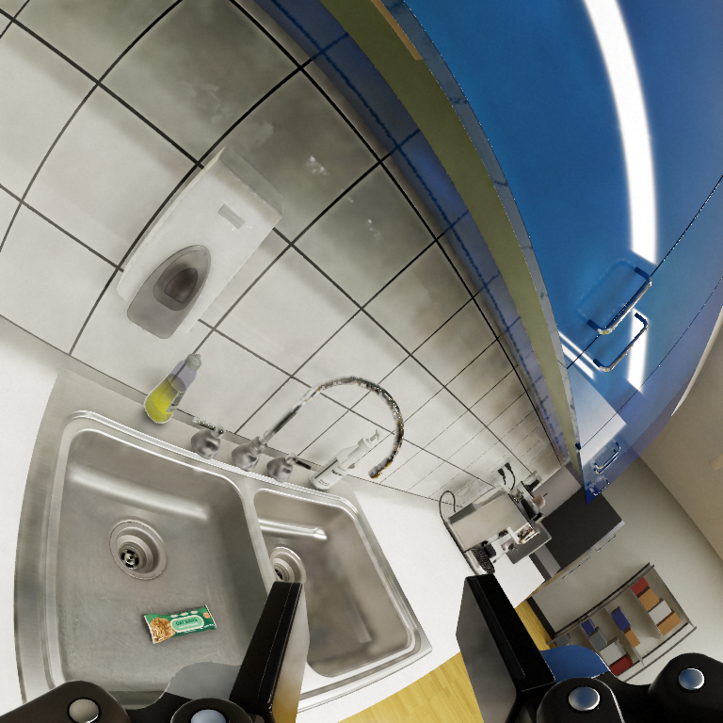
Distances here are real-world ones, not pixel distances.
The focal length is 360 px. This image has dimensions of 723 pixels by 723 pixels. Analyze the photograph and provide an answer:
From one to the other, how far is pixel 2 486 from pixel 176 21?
0.624m

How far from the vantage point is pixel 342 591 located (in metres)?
0.791

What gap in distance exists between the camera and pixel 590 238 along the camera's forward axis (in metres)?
0.269

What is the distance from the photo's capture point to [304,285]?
611mm

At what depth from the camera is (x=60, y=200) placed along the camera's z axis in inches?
13.44

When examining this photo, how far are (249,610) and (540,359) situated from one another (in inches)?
31.06

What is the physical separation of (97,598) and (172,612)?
0.446ft

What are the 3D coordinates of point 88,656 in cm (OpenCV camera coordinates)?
(-37.2, 40.3, 25.8)

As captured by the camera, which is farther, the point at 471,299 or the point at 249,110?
the point at 471,299

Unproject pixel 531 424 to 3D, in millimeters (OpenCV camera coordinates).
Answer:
(759, 280, 1447)

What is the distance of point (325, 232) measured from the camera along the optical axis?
1.846ft

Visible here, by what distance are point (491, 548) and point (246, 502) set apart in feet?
4.678

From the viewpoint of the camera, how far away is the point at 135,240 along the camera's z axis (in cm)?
43.7

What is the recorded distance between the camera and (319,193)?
51.5cm

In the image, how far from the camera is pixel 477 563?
1202 millimetres

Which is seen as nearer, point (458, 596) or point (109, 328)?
point (109, 328)

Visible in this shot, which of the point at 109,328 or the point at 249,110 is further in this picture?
the point at 109,328
